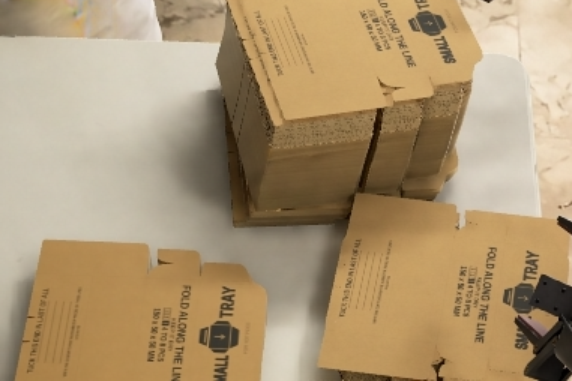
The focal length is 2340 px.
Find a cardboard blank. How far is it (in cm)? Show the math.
Position in the image: (307, 24)
Endpoints: (256, 47), (466, 19)
Size in pixels = sqrt((466 - 256)^2 + (47 - 19)^2) = 212 px
Actual size ≈ 22.1 cm
Distance from the camera = focal length * actual size / size in pixels = 2340 * 22.1 / 212 = 243.9 cm
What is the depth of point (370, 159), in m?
2.35
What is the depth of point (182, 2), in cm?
395.3
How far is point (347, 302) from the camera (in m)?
2.22
